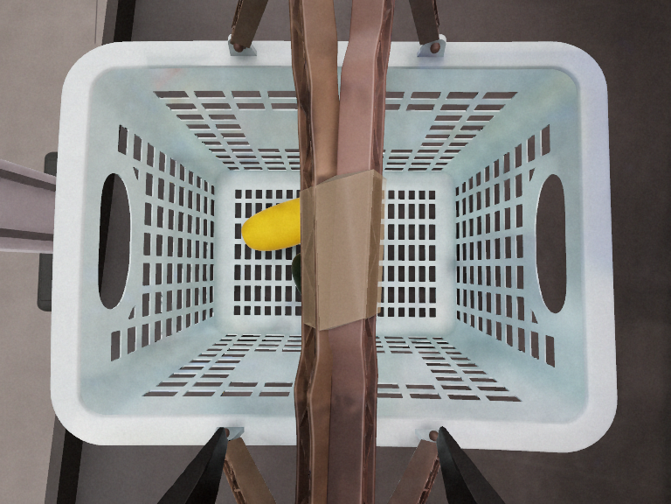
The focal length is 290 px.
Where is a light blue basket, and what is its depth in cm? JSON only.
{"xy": [345, 203], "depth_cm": 9.1}
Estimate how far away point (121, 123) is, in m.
0.25
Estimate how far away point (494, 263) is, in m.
0.31
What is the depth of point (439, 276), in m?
0.40
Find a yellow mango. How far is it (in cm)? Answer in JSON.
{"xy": [261, 235], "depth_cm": 35.4}
